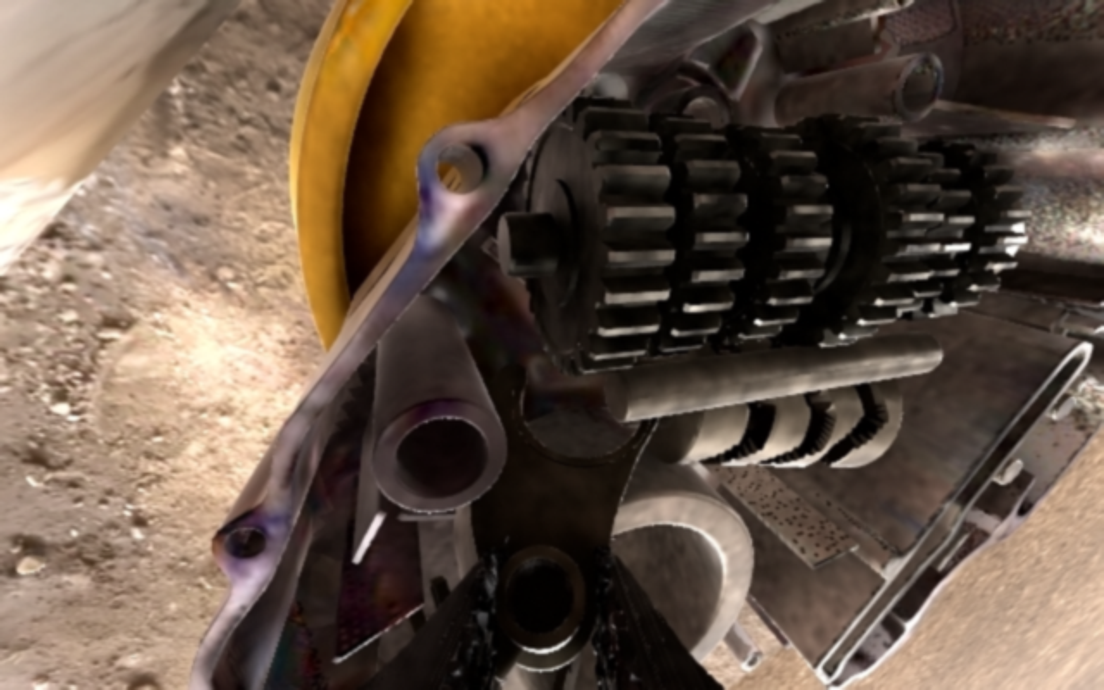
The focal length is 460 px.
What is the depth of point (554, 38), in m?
0.15
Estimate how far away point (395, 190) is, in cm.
14.8
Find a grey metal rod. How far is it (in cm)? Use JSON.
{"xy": [761, 375], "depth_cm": 9.8}
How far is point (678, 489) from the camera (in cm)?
11.1
